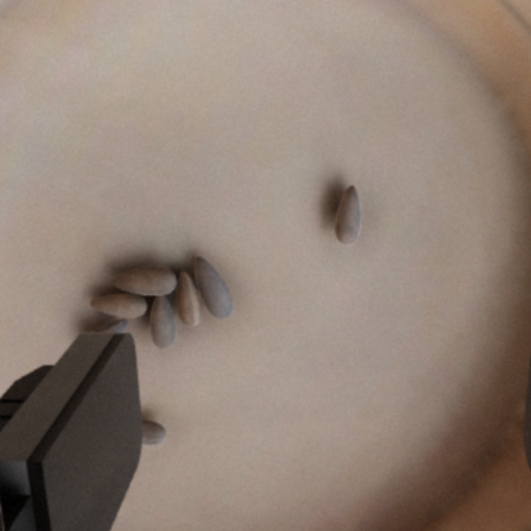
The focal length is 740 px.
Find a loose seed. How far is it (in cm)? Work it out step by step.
Pixel: (343, 219)
Edge pixels: (347, 188), (347, 243)
Apparent size = 243 - 188 = 55 px
True size ~ 1.3 cm
Depth = focal length * true size / apparent size = 740 * 1.3 / 55 = 17.5 cm
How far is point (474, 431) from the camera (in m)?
0.196
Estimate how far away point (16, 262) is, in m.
0.177
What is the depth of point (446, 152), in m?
0.173
